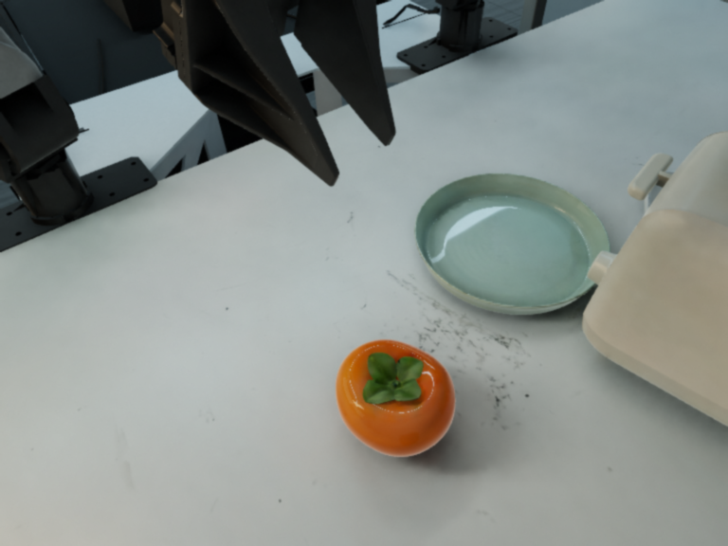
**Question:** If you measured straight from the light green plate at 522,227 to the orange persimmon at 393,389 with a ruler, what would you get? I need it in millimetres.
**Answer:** They're about 253 millimetres apart.

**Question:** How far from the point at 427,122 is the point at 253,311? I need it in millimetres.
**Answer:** About 347 millimetres.

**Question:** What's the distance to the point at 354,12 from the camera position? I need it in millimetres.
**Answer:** The camera is 231 millimetres from the point at 354,12.

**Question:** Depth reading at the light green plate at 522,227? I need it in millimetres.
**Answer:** 539 millimetres, roughly.

